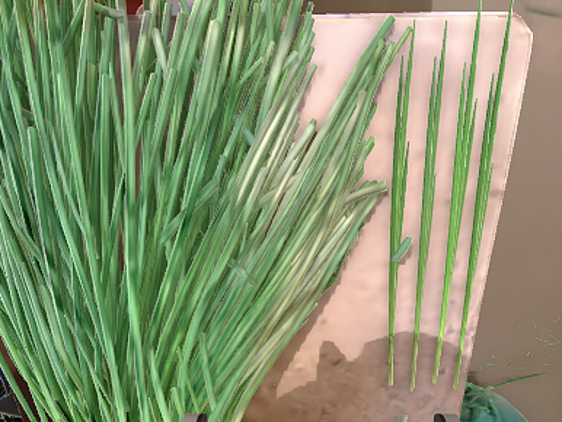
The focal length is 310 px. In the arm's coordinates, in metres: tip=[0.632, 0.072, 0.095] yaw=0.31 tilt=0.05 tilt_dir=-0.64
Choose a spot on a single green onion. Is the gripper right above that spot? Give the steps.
Single green onion: pixel (427, 227)
Spot straight below the gripper: (310, 275)
Gap right in the picture ≈ 0.093 m
Gap up in the picture ≈ 0.031 m
Picture right, in the arm's axes = (cos(yaw), sin(yaw)) = (cos(0.31), sin(0.31)) = (0.952, 0.305)
Picture up, in the arm's axes = (-sin(yaw), cos(yaw)) = (-0.305, 0.952)
Move = gap right × picture right + gap up × picture up = 0.093 × (0.952, 0.305) + 0.031 × (-0.305, 0.952) = (0.079, 0.058) m
New position = tip + move = (0.632, 0.072) + (0.079, 0.058) = (0.711, 0.130) m
Length of the move = √(0.079² + 0.058²) = 0.098 m
Lined up (within 0.02 m)? 0.098 ≥ 0.02, so no
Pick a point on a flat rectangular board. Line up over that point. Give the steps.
Flat rectangular board: pixel (342, 338)
Spot straight below the gripper: (310, 275)
Gap right in the picture ≈ 0.029 m
Gap up in the picture ≈ -0.076 m
Picture right, in the arm's axes = (cos(yaw), sin(yaw)) = (cos(0.31), sin(0.31)) = (0.952, 0.305)
Picture up, in the arm's axes = (-sin(yaw), cos(yaw)) = (-0.305, 0.952)
Move = gap right × picture right + gap up × picture up = 0.029 × (0.952, 0.305) + (-0.076) × (-0.305, 0.952) = (0.051, -0.064) m
New position = tip + move = (0.632, 0.072) + (0.051, -0.064) = (0.683, 0.008) m
Length of the move = √(0.051² + (-0.064)²) = 0.082 m
Lined up before moving (within 0.02 m)? 0.082 ≥ 0.02, so no
